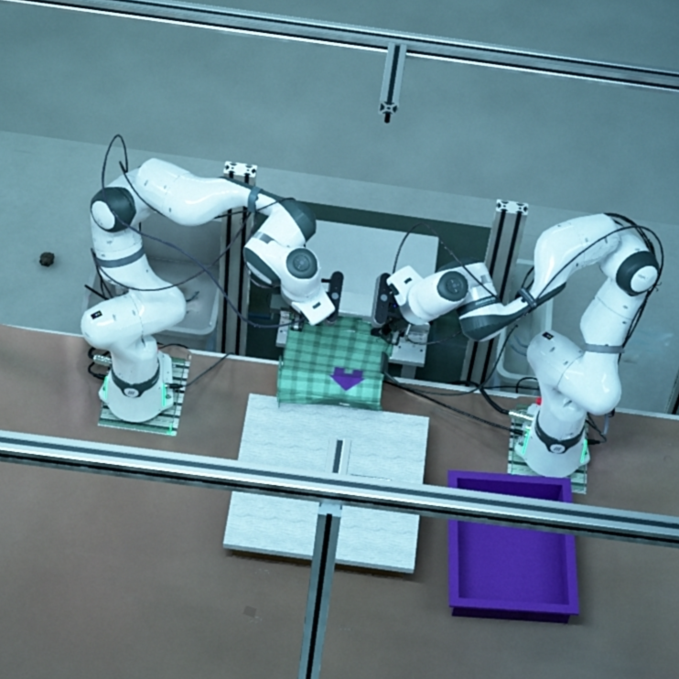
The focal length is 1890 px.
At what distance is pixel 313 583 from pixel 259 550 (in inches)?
40.00

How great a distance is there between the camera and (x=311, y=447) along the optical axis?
15.187ft

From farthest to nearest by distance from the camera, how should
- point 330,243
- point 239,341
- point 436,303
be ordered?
point 330,243 → point 239,341 → point 436,303

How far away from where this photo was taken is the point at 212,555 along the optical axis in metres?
4.508

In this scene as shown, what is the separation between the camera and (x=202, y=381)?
15.864 ft

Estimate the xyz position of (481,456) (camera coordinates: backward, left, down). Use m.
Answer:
(-4.754, -0.357, 0.293)

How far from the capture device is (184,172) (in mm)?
4186

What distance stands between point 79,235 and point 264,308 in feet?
2.416

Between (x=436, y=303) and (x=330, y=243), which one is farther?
(x=330, y=243)

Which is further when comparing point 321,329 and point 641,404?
point 641,404

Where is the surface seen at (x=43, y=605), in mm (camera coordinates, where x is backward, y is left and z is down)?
(-4388, 686, 616)

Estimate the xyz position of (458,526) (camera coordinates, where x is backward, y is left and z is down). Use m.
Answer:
(-4.609, -0.288, 0.455)

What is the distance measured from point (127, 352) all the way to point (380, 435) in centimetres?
66.0

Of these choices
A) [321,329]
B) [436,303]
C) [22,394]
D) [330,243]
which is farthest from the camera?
[330,243]

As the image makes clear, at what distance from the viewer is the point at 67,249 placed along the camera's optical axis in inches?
238.90

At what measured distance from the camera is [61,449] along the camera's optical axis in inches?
128.60

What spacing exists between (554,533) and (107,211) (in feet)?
4.422

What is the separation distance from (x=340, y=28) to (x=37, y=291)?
222.4 centimetres

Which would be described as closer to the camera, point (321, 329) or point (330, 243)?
point (321, 329)

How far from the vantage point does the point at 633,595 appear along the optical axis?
4.529m

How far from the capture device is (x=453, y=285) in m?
4.056

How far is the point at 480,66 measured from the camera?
4003 mm

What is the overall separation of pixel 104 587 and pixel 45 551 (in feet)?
0.574
